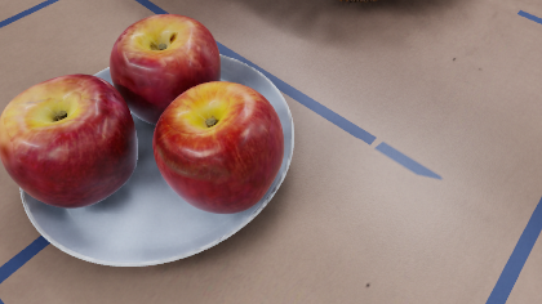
Input: How far is the surface at x=174, y=4 from me, looking through this camera?
[A] 45.9 centimetres [B] 71.0 centimetres [C] 109.8 centimetres [D] 169.8 centimetres
Output: [A] 45.9 centimetres
Input: Which is nearest the camera out of the surface at x=168, y=41 and the surface at x=40, y=125?
[A] the surface at x=40, y=125 [B] the surface at x=168, y=41
Output: [A] the surface at x=40, y=125
Input: quick q: the surface at x=269, y=232 under 50 centimetres from the cam?
[A] Yes [B] No
Output: [A] Yes
Input: Depth to the surface at x=198, y=286, please.
[A] 28.9 centimetres [B] 19.3 centimetres
Output: [A] 28.9 centimetres
Input: Please tell me the depth of the surface at x=53, y=17 as seen from the camera.
[A] 45.4 centimetres [B] 13.5 centimetres [C] 24.8 centimetres
Output: [A] 45.4 centimetres
